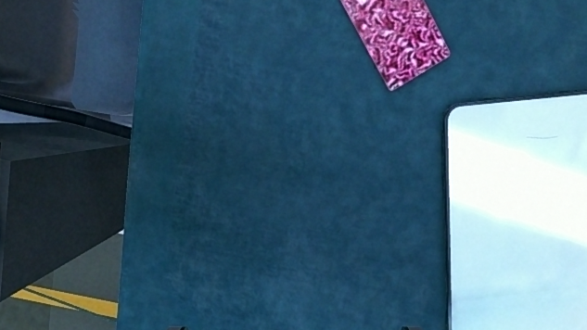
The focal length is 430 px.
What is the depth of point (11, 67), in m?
0.432
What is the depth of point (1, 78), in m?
0.438
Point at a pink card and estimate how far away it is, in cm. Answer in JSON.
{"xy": [377, 3], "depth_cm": 34.7}
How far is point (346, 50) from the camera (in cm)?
35.8
